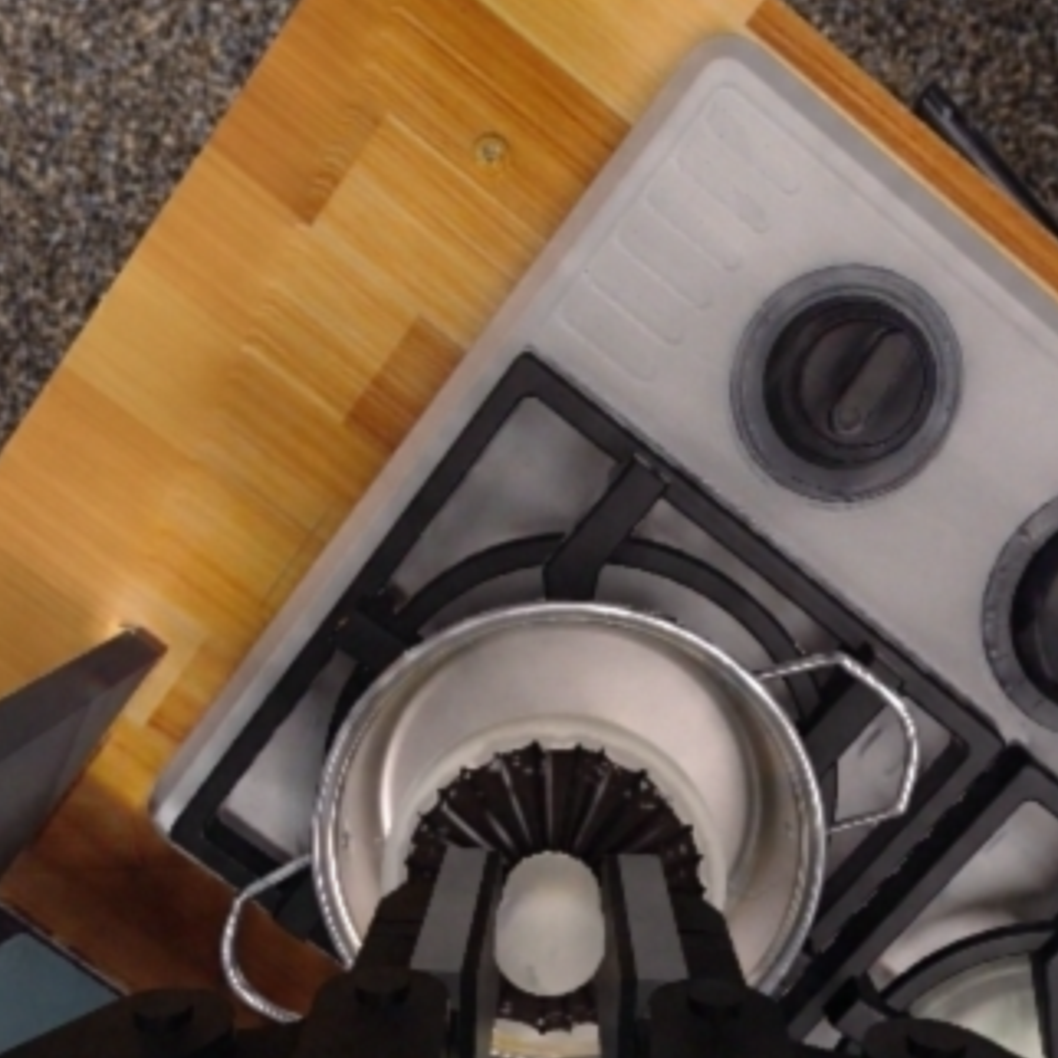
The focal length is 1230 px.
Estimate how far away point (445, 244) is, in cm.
26.9
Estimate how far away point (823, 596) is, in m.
0.263
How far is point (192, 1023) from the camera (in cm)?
10.5
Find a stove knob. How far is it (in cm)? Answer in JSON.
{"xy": [832, 376], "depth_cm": 24.8}
